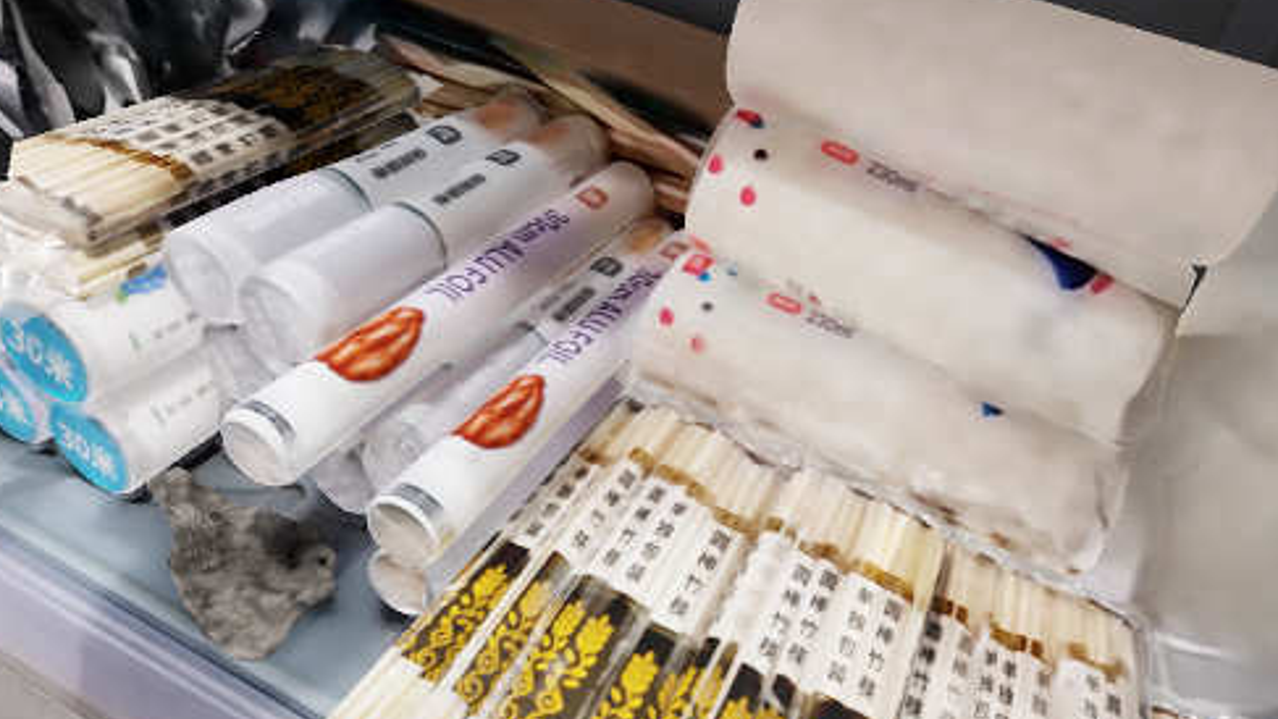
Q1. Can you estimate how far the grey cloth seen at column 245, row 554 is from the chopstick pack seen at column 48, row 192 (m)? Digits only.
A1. 0.177

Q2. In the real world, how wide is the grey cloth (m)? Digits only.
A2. 0.054

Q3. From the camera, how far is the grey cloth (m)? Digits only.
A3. 0.428

